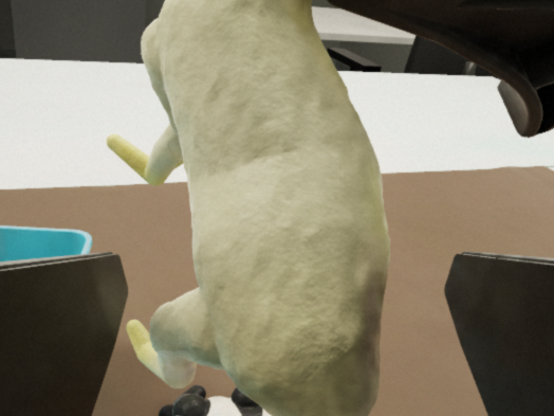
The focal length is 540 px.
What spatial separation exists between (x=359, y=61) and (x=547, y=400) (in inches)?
74.36

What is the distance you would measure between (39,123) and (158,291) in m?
0.46

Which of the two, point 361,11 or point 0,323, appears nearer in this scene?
point 0,323

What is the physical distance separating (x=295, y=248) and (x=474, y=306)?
0.120 ft

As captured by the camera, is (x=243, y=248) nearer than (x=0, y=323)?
No

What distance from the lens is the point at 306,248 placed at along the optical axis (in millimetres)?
91

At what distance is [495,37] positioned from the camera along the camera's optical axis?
5.41 inches

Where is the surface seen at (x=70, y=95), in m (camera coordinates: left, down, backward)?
(0.367, -0.198, -0.968)

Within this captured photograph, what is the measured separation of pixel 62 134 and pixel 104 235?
28.9cm

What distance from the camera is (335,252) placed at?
9.2 cm

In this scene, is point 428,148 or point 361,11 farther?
point 428,148

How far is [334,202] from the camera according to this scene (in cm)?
9.5

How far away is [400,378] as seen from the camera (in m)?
0.45

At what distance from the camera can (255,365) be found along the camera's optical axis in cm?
9.0

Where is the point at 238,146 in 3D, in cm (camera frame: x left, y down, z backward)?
(0.7, -1.1, -9.9)

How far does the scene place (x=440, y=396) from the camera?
0.43m

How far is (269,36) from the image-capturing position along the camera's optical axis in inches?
3.92
